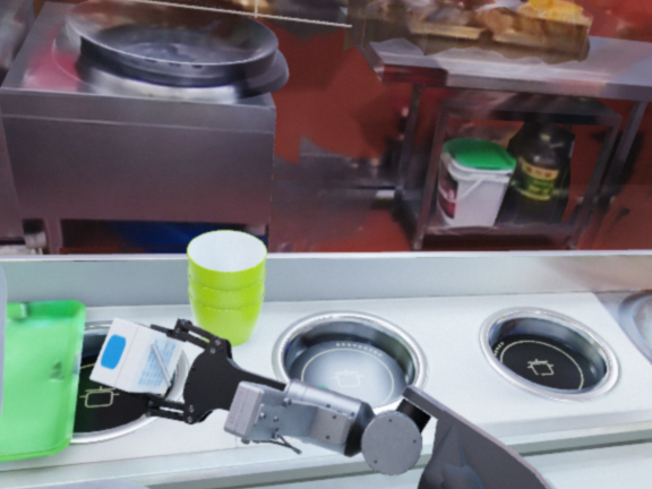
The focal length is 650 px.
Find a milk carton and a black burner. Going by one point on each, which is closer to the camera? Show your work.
Milk carton: pixel (140, 362), depth ≈ 61.7 cm
Black burner: pixel (529, 341), depth ≈ 116.2 cm
Compare the depths: 61.7 < 116.2
Closer to the camera: milk carton
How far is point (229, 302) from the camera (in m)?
0.90
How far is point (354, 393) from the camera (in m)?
0.98
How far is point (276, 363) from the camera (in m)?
0.94
